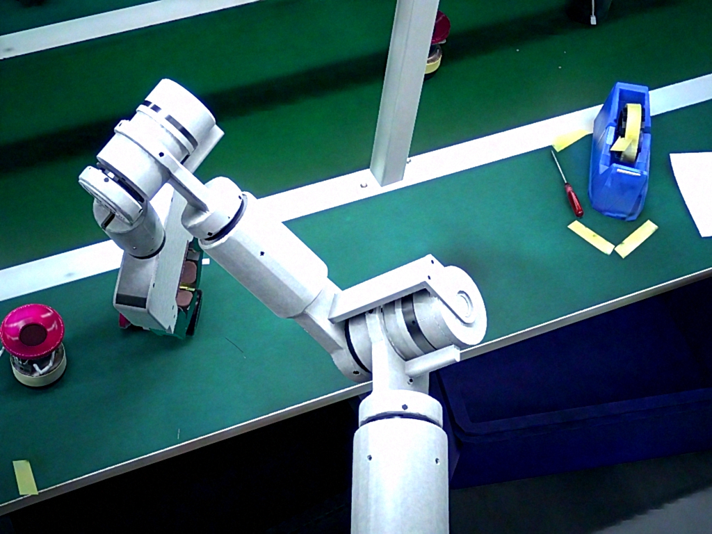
Which is at less depth: the spot at 701,180 or the spot at 557,383?
A) the spot at 557,383 B) the spot at 701,180
B) the spot at 701,180
Find the difference in distance from the camera, the spot at 464,376 versus the spot at 629,207.
A) 0.70 metres B) 1.31 metres C) 0.37 metres
A) 0.70 metres
So which is further, the spot at 665,308 or the spot at 562,432?
A) the spot at 665,308 B) the spot at 562,432
A) the spot at 665,308
How far off is the spot at 654,430 from whoever took this picture?
A) 0.65 metres B) 4.41 metres C) 1.23 metres D) 2.33 metres
D) 2.33 metres
Find the real distance, not the image one, between the spot at 701,180 and the spot at 654,430.
A) 1.36 metres B) 0.62 metres C) 0.29 metres D) 0.13 metres
B) 0.62 metres
Report the point-to-point distance between the spot at 562,432 and the spot at 665,308.
A) 0.89 metres B) 0.53 metres C) 0.32 metres D) 1.47 metres
B) 0.53 metres
